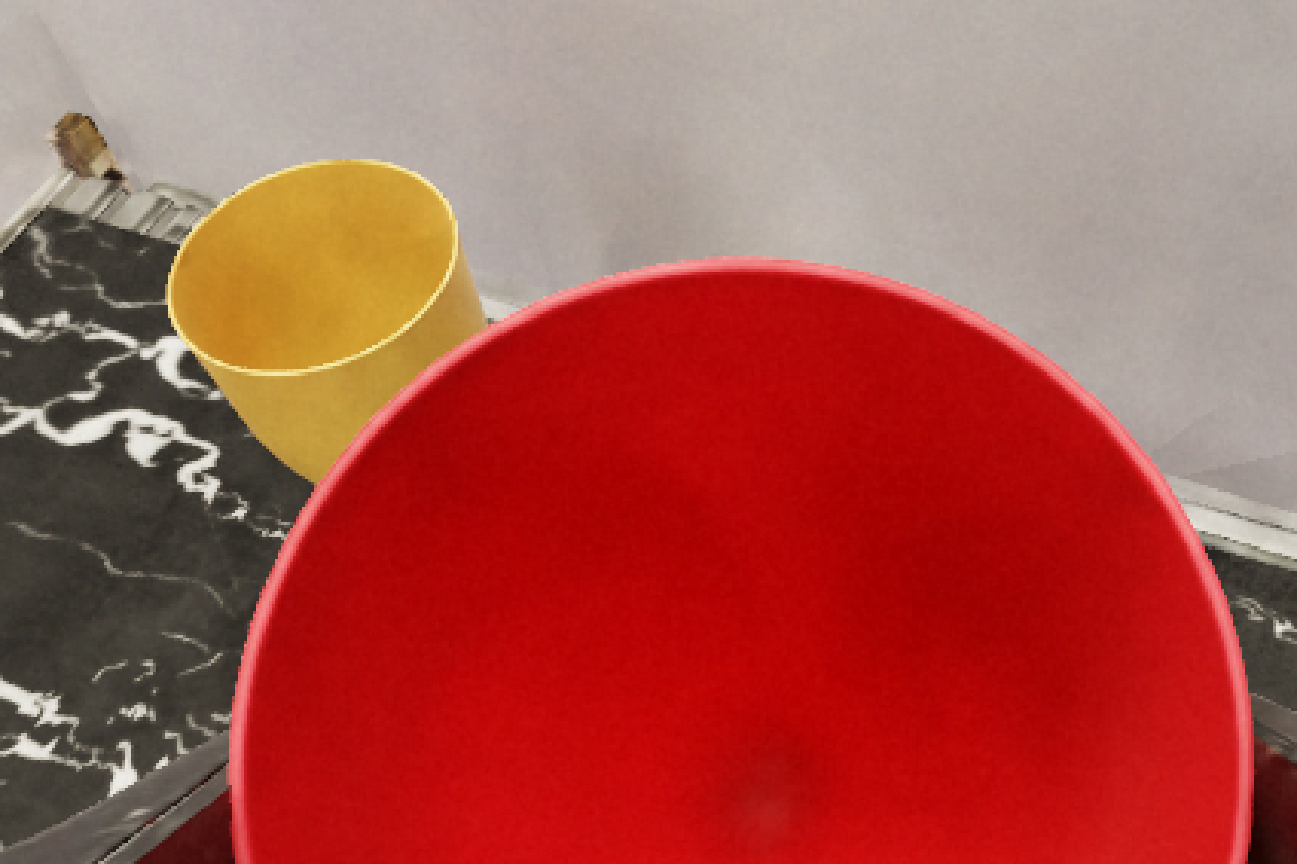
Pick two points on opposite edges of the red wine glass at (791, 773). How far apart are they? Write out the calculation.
Physical size ≈ 8.5 cm
Edge pixels: (228, 773), (1253, 773)
Apparent size = 1253 − 228 = 1025 px
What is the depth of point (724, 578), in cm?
19.9
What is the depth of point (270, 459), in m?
0.591
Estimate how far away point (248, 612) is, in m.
0.551
